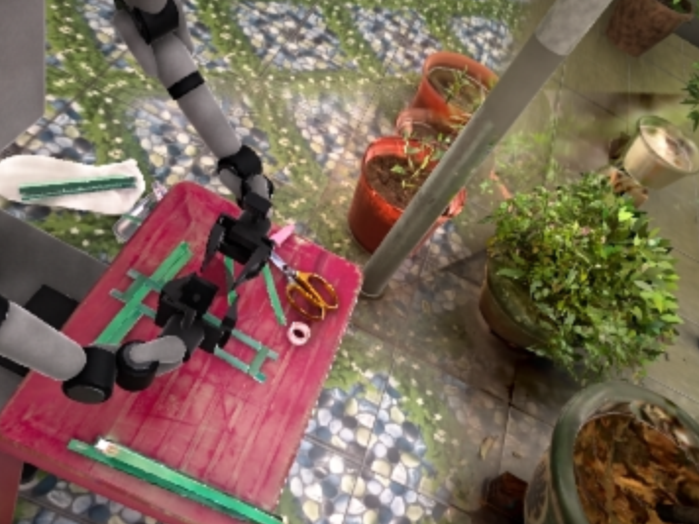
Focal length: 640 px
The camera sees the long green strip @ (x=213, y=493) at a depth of 0.94 m.
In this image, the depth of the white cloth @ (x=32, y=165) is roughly 1.74 m.
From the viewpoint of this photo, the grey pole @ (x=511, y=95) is 1.41 m away.
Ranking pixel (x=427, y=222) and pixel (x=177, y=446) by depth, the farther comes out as pixel (x=427, y=222).
